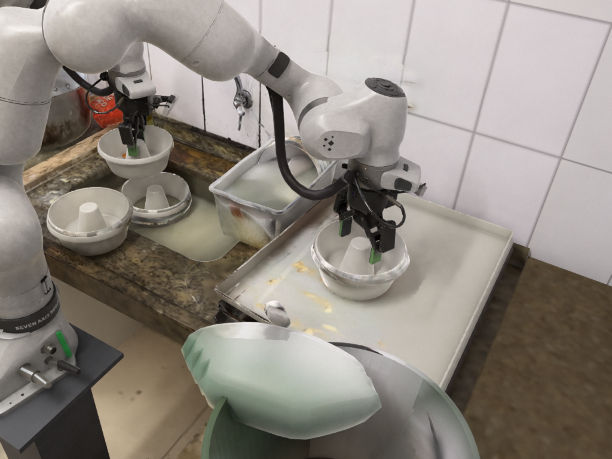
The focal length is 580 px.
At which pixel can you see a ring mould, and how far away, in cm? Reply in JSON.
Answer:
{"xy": [169, 181], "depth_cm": 165.9}

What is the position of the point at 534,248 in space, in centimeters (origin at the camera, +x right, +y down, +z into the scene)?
(54.2, 4.5, 138.4)

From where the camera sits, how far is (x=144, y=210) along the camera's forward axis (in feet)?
4.971

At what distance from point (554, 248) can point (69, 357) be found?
1.070 meters

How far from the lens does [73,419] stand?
1.131m

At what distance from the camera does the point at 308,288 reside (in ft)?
3.823

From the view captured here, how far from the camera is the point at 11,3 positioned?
122.6cm

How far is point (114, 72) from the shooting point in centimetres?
134.6

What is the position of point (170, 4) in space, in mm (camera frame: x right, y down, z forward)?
(-179, -297, 771)

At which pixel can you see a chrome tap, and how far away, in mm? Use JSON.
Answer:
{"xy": [246, 98], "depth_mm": 1573}

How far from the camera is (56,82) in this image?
1.838m

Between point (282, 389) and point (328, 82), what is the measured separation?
53.5 centimetres

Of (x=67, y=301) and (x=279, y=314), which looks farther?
(x=67, y=301)

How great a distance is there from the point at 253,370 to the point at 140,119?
3.055 feet

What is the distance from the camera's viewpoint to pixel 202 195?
1.670 m

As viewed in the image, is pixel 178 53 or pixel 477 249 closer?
pixel 178 53

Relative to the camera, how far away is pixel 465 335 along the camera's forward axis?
3.524ft

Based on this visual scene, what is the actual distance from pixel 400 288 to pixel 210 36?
2.061ft

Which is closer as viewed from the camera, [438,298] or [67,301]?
[438,298]
